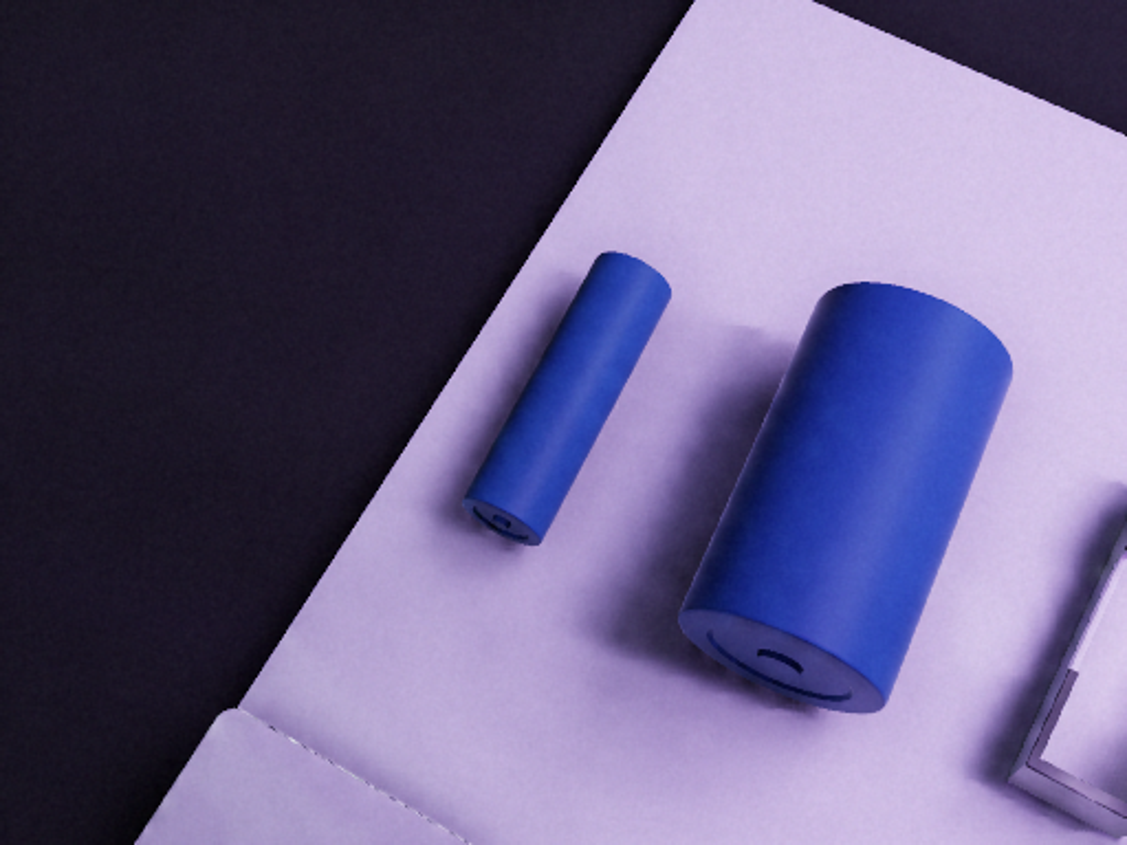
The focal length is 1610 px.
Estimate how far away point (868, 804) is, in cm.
24.5
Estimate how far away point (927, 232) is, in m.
0.28
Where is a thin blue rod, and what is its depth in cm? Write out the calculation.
Position in the image: (582, 348)
Endpoints: (495, 532), (644, 261)
Size in pixels = sqrt((644 - 495)^2 + (532 - 261)^2) = 309 px
Real size ≈ 5.1 cm
Distance = focal length * real size / size in pixels = 1610 * 5.1 / 309 = 26.6 cm
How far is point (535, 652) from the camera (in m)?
0.26
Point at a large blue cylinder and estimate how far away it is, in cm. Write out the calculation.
Position in the image: (877, 540)
Endpoints: (770, 689), (928, 295)
Size in pixels = sqrt((928 - 770)^2 + (689 - 295)^2) = 424 px
Real size ≈ 6.5 cm
Distance = focal length * real size / size in pixels = 1610 * 6.5 / 424 = 24.7 cm
